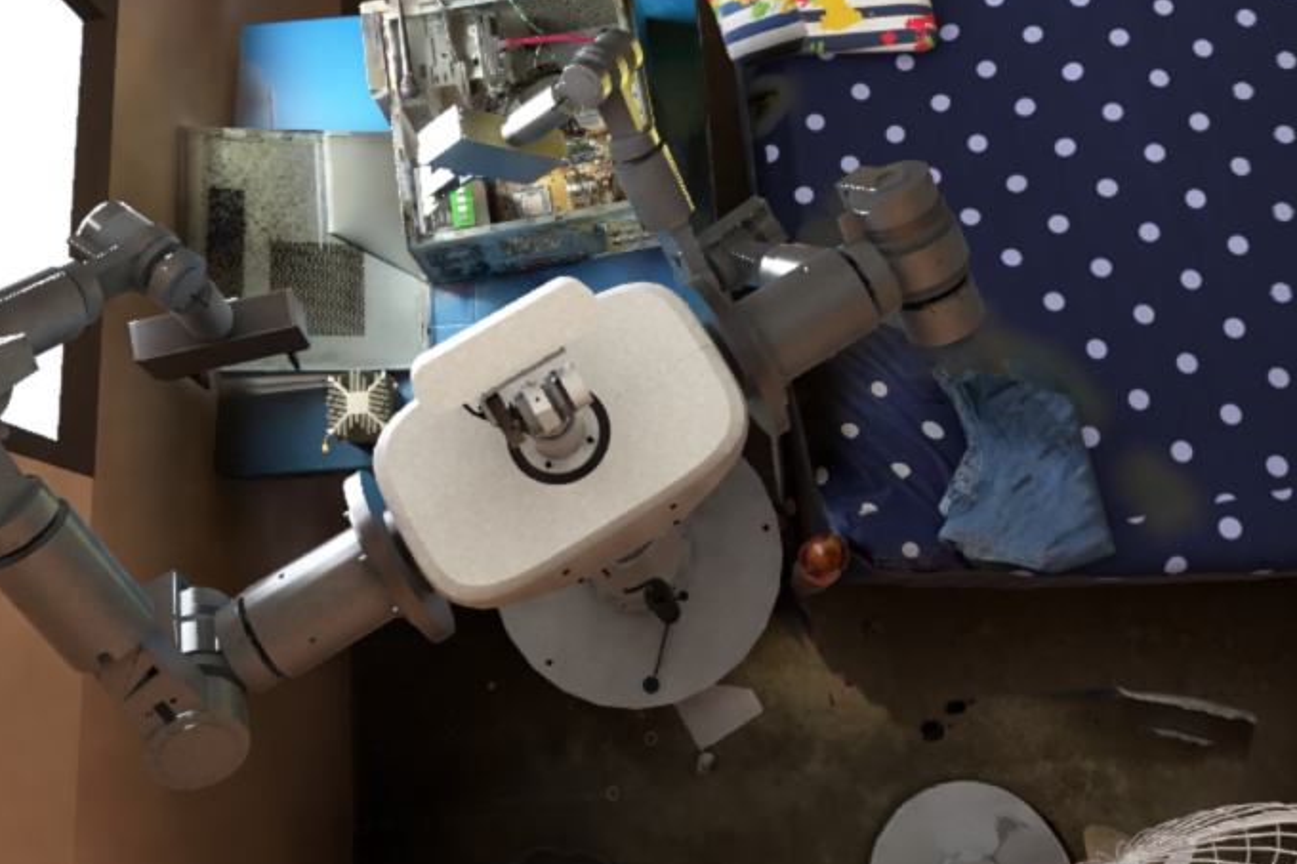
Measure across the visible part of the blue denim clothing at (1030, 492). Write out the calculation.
Physical size ≈ 26.7 cm
Edges: (1023, 566), (1040, 389)
Size in the image = √((1040 - 1023)² + (566 - 389)²) = 178 px
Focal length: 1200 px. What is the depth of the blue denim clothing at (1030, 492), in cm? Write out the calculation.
Depth = focal length · physical size / size in the image = 1200 · 26.7 / 178 = 180.0 cm
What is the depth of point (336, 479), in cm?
234.4
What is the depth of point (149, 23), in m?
1.69
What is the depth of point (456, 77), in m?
1.76
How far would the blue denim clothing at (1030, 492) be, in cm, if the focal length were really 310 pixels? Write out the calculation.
Depth = focal length · physical size / size in the image = 310 · 26.7 / 178 = 46.5 cm
